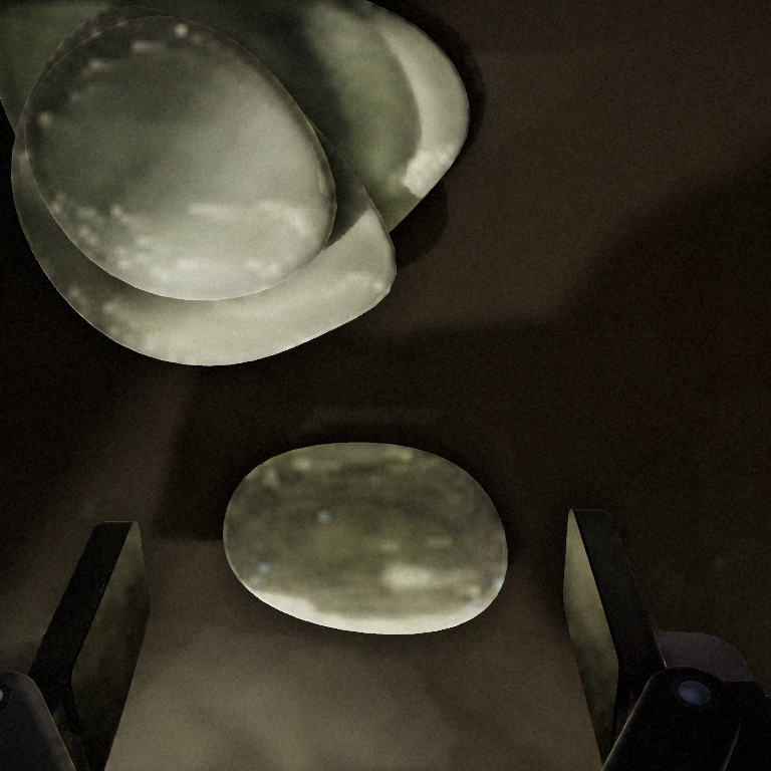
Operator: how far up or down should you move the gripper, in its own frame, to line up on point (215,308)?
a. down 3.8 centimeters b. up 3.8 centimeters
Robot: b
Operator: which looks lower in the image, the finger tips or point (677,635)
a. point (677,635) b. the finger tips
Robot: a
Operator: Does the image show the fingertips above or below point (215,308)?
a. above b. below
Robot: b
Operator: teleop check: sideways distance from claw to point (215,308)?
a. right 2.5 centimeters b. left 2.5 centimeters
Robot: b
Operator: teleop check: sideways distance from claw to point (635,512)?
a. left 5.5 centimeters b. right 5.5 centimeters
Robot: b
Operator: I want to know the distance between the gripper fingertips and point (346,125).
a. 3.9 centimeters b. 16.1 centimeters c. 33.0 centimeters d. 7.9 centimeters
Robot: d
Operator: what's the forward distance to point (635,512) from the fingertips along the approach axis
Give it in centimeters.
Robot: 1.4 centimeters
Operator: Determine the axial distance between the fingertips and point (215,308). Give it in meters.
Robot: 0.014 meters
